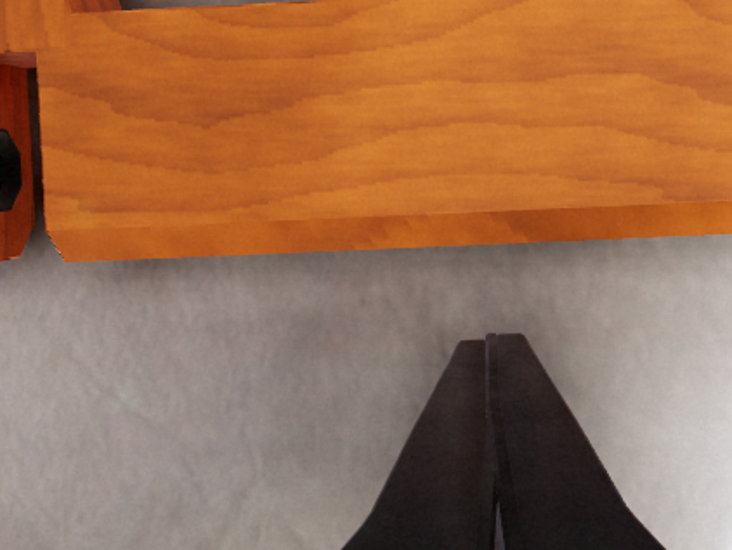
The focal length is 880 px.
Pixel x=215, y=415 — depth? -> Estimated at 0.120 meters.
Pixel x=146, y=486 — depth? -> Estimated at 0.123 meters.
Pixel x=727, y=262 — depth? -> Estimated at 0.108 meters.
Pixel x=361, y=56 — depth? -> Estimated at 0.095 meters.
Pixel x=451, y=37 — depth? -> Estimated at 0.093 meters.
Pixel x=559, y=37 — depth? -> Estimated at 0.092 meters.
